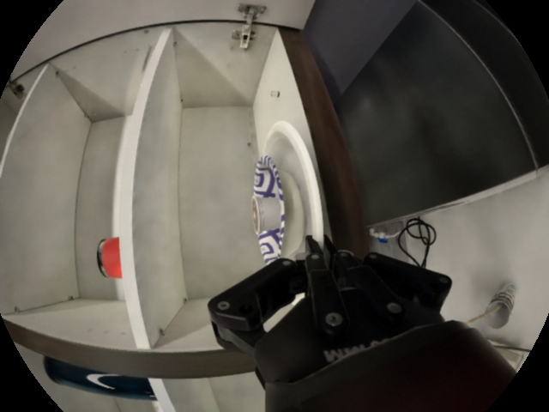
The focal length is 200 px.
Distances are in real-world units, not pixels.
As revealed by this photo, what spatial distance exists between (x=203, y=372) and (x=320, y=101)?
407mm

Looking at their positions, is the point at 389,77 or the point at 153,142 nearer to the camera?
the point at 153,142

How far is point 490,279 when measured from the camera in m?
0.377

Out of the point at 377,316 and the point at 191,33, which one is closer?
the point at 377,316

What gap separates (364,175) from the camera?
464mm

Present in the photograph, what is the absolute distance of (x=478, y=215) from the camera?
44.7 cm

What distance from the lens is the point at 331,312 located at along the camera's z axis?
6.7 cm

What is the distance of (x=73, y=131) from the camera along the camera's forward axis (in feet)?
1.183

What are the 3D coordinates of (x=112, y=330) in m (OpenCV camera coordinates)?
(-0.241, 0.185, 0.194)

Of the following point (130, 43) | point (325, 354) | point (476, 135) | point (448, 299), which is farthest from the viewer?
point (448, 299)

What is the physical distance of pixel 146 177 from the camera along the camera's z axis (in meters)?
0.247

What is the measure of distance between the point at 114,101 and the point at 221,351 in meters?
0.684

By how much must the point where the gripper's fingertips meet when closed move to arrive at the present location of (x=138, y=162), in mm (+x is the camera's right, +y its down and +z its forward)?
(-208, -89, 50)

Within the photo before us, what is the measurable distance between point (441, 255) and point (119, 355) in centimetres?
97.1

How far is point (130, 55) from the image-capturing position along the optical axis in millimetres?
303

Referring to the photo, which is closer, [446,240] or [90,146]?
[90,146]

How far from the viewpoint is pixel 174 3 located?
21.6 centimetres

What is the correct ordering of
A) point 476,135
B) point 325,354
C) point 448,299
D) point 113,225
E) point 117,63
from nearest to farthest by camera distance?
point 325,354
point 476,135
point 117,63
point 113,225
point 448,299

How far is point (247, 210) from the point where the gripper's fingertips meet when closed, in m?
0.387

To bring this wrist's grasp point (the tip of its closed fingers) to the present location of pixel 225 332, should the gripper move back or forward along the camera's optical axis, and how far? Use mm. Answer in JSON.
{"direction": "back", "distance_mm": 91}

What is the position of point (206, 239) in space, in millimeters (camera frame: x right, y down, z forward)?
(-174, 86, 492)

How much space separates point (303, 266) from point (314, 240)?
34 millimetres

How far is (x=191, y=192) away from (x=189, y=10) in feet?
1.461

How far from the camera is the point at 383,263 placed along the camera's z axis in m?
0.106

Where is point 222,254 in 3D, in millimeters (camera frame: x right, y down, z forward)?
(-132, 123, 495)

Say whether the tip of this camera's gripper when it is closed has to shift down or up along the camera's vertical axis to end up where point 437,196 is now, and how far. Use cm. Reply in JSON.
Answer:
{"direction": "up", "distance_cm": 5.1}

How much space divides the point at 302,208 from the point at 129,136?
239mm
